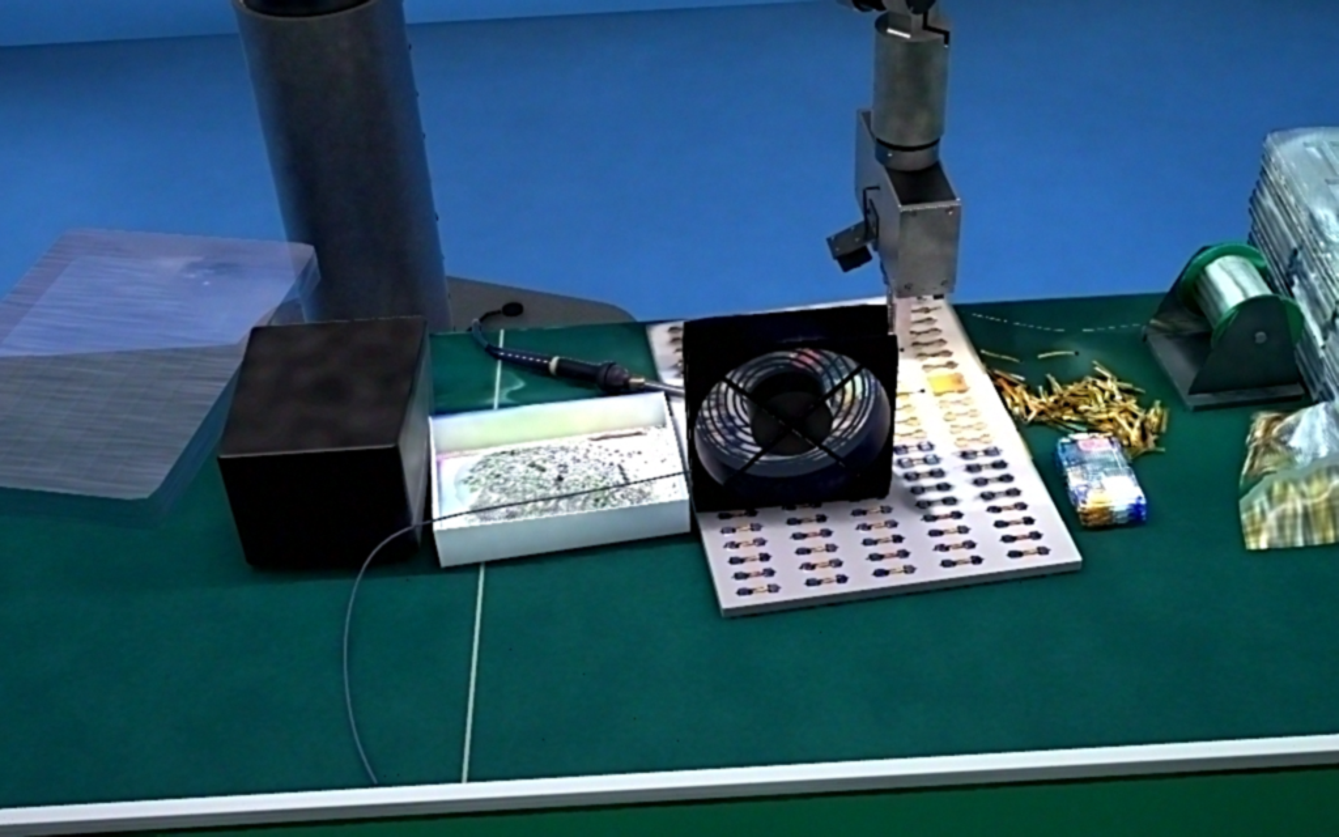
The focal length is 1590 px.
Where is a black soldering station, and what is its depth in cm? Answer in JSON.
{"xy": [336, 394], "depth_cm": 108.1}
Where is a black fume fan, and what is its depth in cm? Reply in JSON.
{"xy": [827, 373], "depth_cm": 107.2}
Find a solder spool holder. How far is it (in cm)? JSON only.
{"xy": [1228, 379], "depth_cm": 118.1}
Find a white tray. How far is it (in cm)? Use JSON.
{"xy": [644, 432], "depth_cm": 118.8}
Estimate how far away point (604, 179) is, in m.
3.03
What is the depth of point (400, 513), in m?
1.07
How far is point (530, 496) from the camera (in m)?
1.12
